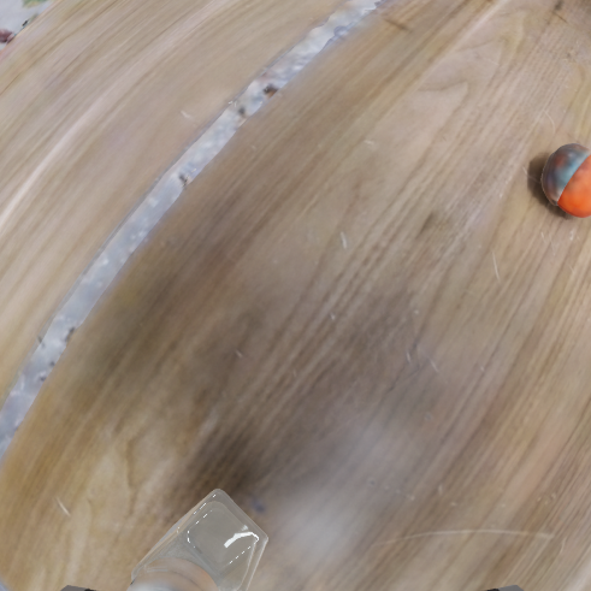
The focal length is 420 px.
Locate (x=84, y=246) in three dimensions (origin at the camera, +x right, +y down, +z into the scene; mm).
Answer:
(-128, -32, 237)

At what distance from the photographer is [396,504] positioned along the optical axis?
0.650 ft

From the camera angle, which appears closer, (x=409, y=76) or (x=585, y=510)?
(x=585, y=510)

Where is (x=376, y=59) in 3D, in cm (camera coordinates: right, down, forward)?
(5.4, -16.5, 26.1)

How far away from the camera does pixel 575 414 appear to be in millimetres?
204

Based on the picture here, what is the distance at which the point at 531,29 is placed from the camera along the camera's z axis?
0.271 meters

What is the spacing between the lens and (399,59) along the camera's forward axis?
261 mm

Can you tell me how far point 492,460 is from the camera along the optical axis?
7.91 inches

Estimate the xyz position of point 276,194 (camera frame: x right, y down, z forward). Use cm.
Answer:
(-1.1, -5.8, 23.9)

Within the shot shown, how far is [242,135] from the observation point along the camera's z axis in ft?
0.818

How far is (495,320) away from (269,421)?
0.136m

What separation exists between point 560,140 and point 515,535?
25.9cm

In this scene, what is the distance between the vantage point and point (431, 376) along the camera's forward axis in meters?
0.213

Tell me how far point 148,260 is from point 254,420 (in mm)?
108

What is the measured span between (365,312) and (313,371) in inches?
1.63

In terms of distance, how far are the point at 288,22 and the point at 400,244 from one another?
19.2cm

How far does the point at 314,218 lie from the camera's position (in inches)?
9.24

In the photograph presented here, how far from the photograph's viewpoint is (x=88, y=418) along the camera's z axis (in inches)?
8.43

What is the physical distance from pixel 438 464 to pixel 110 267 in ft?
0.704

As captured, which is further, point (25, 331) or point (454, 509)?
point (25, 331)
